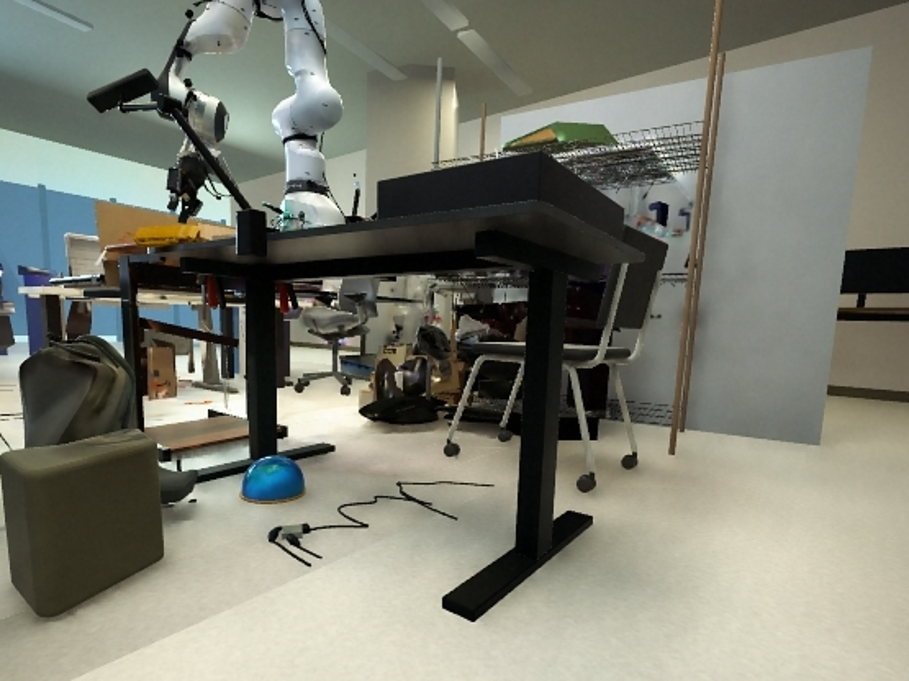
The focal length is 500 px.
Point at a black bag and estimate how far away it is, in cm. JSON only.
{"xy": [384, 408], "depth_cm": 235.0}
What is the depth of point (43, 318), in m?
2.576
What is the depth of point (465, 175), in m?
0.864
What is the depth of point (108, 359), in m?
1.073
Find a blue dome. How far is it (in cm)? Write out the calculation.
Location: (269, 477)
Endpoints: (244, 479), (304, 479)
Size in pixels = 304 − 244 = 60 px
True size ≈ 16.3 cm
Distance from the camera = focal length × true size / size in pixels = 500 × 16.3 / 60 = 135.8 cm
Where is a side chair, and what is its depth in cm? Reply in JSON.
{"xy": [631, 285], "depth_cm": 156.5}
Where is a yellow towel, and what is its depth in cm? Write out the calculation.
Location: (149, 234)
Endpoints: (134, 237), (199, 233)
Size in pixels = √((199 − 134)² + (237 − 233)²) = 65 px
True size ≈ 17.3 cm
Distance from the camera = focal length × true size / size in pixels = 500 × 17.3 / 65 = 133.1 cm
